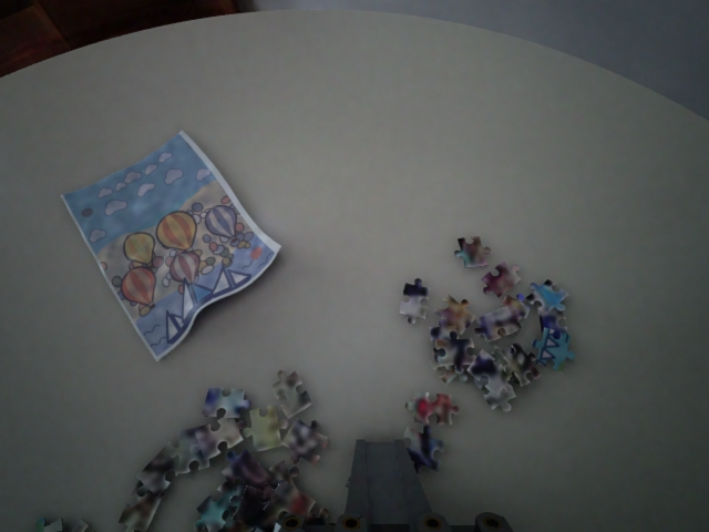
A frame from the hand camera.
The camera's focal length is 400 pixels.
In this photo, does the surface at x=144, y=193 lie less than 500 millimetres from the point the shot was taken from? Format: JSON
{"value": true}
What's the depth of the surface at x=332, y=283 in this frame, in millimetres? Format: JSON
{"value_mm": 240}
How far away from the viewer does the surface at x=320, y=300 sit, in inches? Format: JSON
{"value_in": 9.3}
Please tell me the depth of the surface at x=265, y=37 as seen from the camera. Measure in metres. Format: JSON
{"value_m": 0.330}
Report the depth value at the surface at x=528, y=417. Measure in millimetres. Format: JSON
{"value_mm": 208}
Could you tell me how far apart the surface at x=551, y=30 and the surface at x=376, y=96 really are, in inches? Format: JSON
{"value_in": 15.4}
